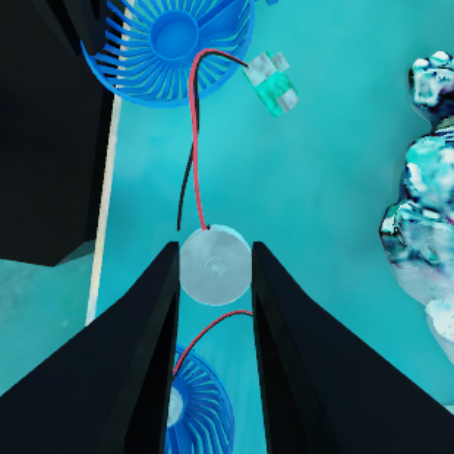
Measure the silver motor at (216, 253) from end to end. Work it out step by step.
Physical span ≈ 2.5 cm
Endpoints: (216, 224), (216, 306)
Apparent span = 306 − 224 = 82 px
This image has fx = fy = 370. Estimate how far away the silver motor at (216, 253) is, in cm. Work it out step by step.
Distance = focal length × physical span / apparent span = 370 × 2.5 / 82 = 11.3 cm
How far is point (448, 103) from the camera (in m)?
0.189
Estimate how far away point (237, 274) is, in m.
0.111
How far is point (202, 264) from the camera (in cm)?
11.1
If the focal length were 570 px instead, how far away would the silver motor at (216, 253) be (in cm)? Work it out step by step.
Distance = focal length × physical span / apparent span = 570 × 2.5 / 82 = 17.4 cm
